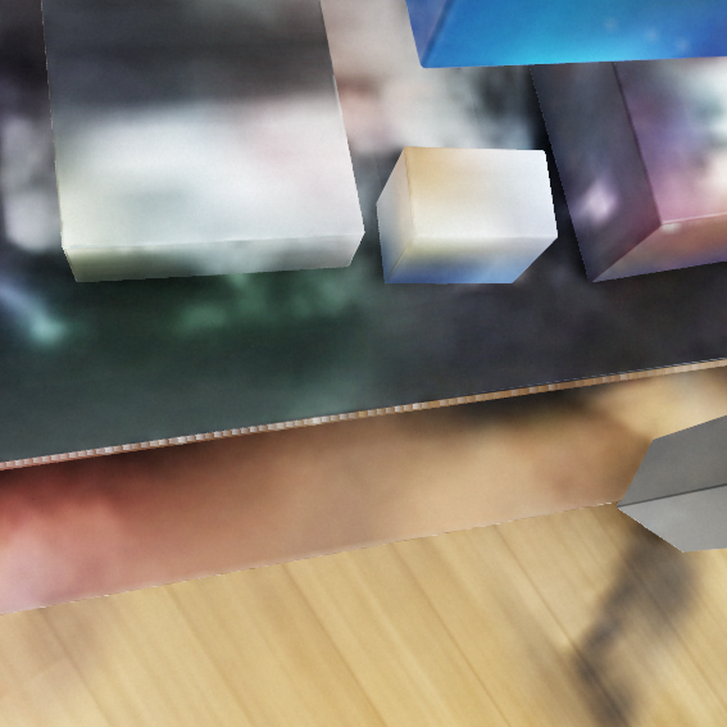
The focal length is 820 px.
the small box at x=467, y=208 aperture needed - 8.3 cm
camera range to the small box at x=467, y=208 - 35.6 cm
